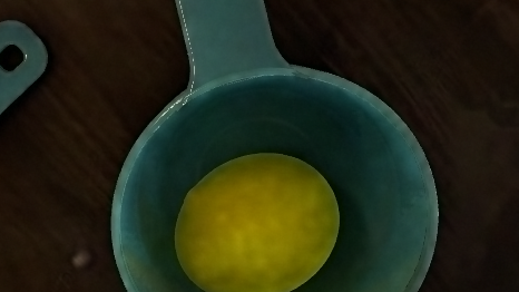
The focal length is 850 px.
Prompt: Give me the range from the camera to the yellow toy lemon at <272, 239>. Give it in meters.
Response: 0.248 m.

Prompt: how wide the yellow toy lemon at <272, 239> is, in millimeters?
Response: 52 mm.

